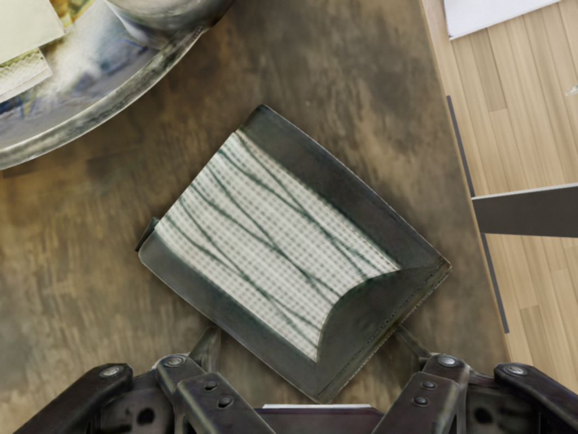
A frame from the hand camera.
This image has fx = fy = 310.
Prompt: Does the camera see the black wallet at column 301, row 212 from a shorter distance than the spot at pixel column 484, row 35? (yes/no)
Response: yes

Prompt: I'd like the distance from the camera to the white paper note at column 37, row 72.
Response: approx. 14.1 cm

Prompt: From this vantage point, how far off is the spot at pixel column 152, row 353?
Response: approx. 15.8 cm

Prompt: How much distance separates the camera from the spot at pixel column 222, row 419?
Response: approx. 6.9 cm

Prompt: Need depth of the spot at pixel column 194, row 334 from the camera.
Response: approx. 15.8 cm

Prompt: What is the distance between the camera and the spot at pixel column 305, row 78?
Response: approx. 16.2 cm

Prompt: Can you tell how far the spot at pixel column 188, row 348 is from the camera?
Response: approx. 15.8 cm

